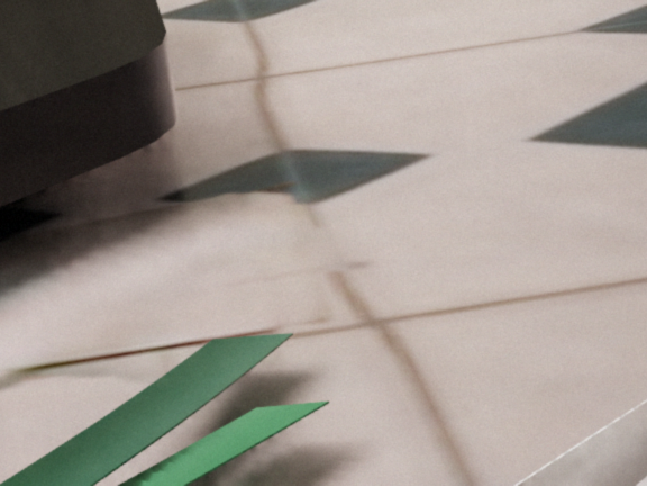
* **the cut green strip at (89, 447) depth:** 45.6 cm
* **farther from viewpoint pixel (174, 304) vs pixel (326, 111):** pixel (326, 111)
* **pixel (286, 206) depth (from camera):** 67.8 cm
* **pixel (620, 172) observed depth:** 66.8 cm
